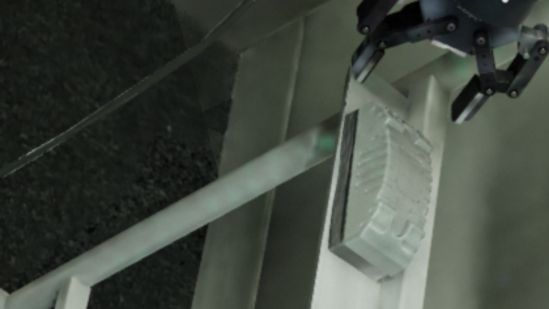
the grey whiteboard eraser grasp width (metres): 0.08
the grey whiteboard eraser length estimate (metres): 0.14
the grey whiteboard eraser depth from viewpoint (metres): 2.03
